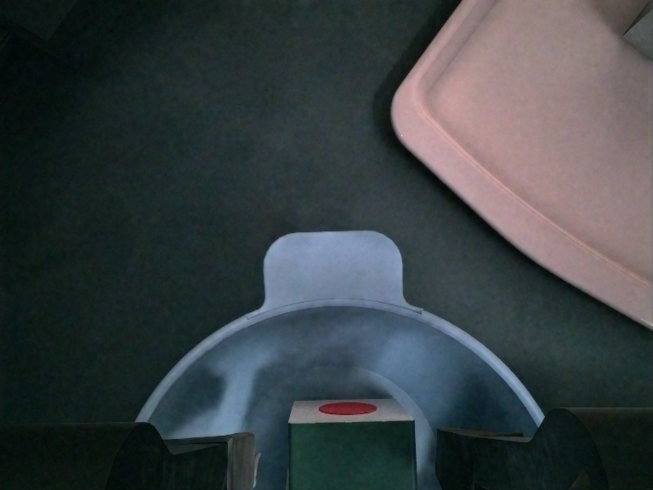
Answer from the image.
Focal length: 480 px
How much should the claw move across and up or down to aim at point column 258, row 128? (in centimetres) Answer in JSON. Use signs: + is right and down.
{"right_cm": -3.2, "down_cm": -11.0}

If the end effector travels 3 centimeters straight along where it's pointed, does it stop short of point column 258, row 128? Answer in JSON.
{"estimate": true}

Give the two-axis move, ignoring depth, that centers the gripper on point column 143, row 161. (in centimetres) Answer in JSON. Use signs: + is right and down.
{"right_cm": -7.6, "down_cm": -9.7}

